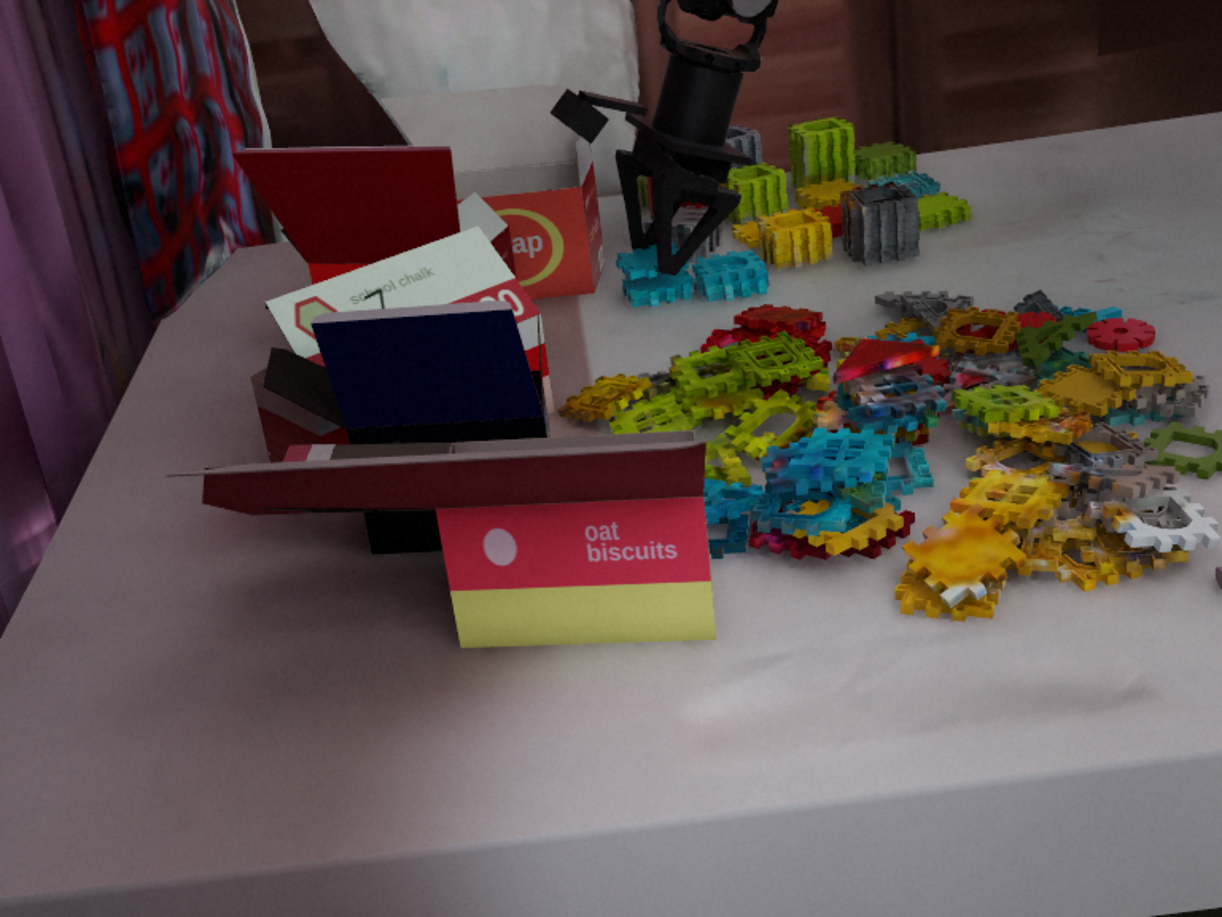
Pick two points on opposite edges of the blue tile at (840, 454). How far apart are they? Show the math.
True span ~ 5.2 cm
Opposite edges: (794, 453), (890, 456)
Span in the image = sqrt((890 - 794)**2 + (456 - 453)**2) = 96 px
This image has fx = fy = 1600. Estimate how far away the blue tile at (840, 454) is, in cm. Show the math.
Depth = focal length * true span / span in the image = 1600 * 5.2 / 96 = 86.7 cm
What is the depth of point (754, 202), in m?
1.366
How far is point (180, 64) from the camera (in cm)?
135.3
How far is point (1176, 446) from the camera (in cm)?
93.9
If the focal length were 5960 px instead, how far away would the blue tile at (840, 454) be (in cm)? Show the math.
Depth = focal length * true span / span in the image = 5960 * 5.2 / 96 = 322.8 cm
